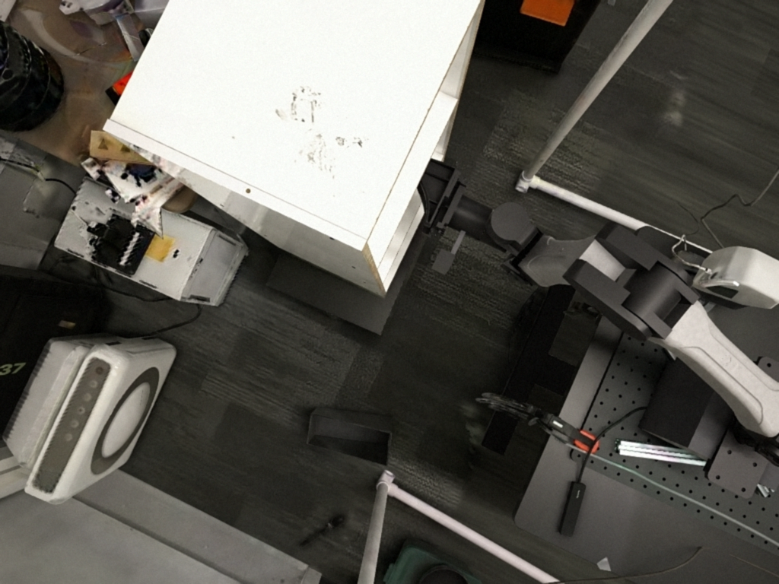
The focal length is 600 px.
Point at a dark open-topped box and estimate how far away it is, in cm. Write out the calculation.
Pixel: (325, 422)
Endpoints: (308, 430), (391, 441)
Apparent size = √((391 − 308)² + (441 − 430)²) = 84 px
Real size ≈ 27.6 cm
Depth = focal length × real size / apparent size = 600 × 27.6 / 84 = 197.1 cm
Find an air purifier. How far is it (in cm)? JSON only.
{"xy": [112, 385], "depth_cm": 154.1}
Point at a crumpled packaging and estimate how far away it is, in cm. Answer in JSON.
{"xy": [148, 192], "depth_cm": 130.1}
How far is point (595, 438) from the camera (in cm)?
106.7
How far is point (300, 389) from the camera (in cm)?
198.5
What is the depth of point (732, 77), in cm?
202.9
